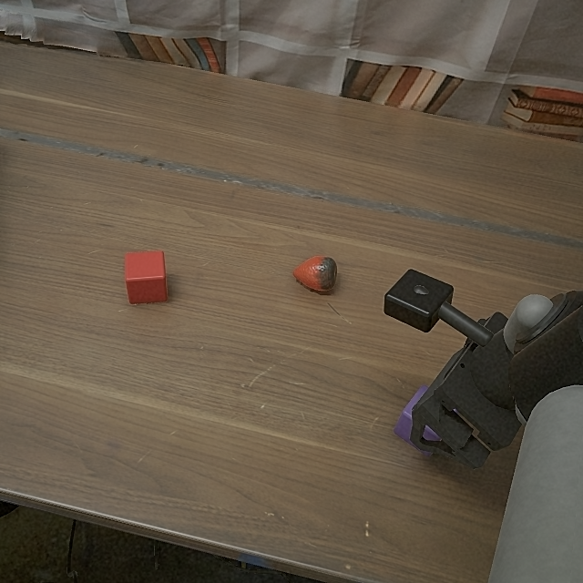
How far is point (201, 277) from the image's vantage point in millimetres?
675

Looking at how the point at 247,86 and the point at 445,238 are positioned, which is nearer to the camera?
the point at 445,238

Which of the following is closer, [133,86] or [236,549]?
[236,549]

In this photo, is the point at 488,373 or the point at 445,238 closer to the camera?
the point at 488,373

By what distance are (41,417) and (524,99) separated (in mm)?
829

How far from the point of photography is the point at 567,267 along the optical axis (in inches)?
29.35

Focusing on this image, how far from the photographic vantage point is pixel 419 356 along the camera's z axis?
63.0 cm

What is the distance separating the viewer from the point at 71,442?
52.9cm

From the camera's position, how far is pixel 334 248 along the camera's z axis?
2.387 ft

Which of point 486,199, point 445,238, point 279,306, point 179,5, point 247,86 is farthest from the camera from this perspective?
point 247,86

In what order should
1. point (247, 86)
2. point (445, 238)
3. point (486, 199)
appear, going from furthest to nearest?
1. point (247, 86)
2. point (486, 199)
3. point (445, 238)

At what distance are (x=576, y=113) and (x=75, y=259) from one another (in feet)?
2.595

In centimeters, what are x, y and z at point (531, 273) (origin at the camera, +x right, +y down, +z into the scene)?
(30.2, -2.2, 73.1)

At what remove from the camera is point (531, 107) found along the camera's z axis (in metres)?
0.931

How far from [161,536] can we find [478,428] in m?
0.277

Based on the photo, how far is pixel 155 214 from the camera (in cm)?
73.7

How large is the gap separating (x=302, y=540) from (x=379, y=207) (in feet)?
1.488

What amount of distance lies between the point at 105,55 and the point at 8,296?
0.528 meters

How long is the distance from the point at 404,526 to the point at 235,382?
208 mm

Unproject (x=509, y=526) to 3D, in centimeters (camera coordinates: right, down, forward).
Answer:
(8.6, 9.3, 23.0)

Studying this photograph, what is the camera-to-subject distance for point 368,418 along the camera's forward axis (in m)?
0.574

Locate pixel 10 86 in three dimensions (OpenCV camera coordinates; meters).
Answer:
(-0.432, -0.316, 0.893)

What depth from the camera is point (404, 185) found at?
2.707ft
